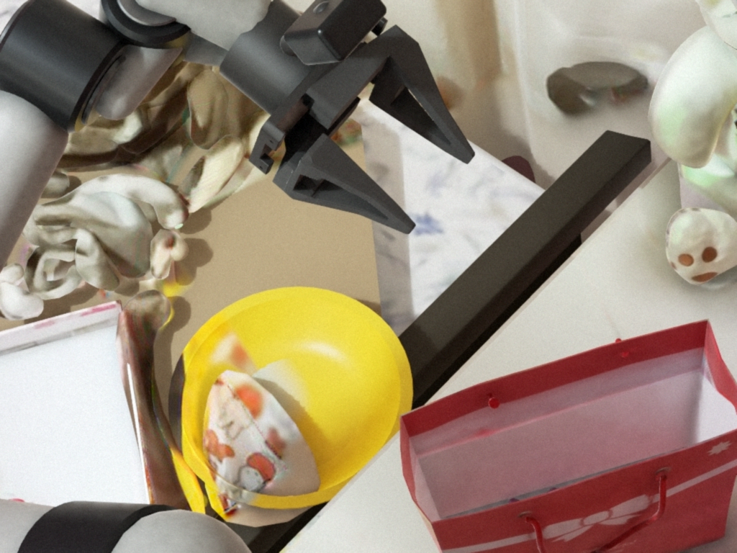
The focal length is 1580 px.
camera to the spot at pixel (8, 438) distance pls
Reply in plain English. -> Measured from the camera, the spot at pixel (8, 438) is 4.7ft away.
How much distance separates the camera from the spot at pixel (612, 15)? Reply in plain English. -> Measured from the camera, the spot at pixel (612, 15) is 4.5ft away.
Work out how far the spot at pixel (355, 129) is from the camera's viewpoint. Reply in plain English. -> The distance from the camera to the spot at pixel (355, 129) is 5.0ft.
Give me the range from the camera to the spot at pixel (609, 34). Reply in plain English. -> The distance from the camera to the spot at pixel (609, 34) is 4.6ft.
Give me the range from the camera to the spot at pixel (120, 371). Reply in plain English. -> Along the camera's viewing axis, the spot at pixel (120, 371) is 4.6ft out.
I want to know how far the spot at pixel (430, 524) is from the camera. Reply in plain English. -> The range from the camera to the spot at pixel (430, 524) is 3.0ft.
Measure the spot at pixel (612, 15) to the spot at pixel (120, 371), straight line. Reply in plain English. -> The estimated distance from the spot at pixel (120, 371) to the spot at pixel (612, 15) is 1.8ft.
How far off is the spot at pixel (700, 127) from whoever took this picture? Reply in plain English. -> The scene depth at the spot at pixel (700, 127) is 3.8ft.
